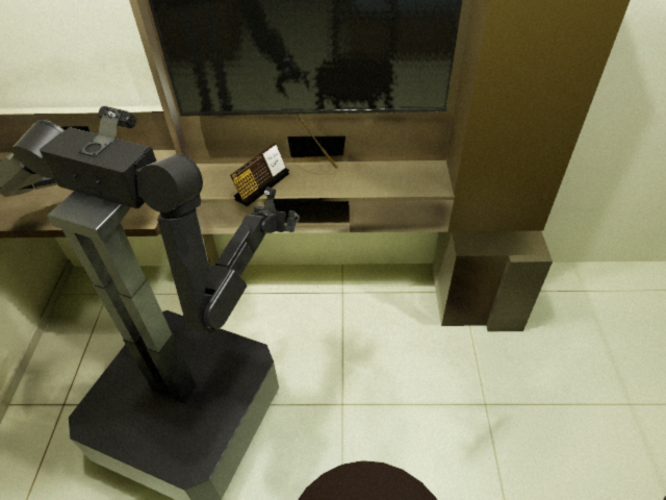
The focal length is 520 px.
Estimate the real-world distance between point column 44, row 379 and point column 179, row 148.
Options: 2 ft | 4 ft | 1 ft
Answer: 4 ft
Find the distance between point column 226, row 126 and point column 440, row 25. A rough figure will do.
Answer: 3 ft
Please compute the straight-line distance between the desk calendar at pixel column 275, row 170 and point column 479, row 199. A rough figure will do.
Answer: 3 ft
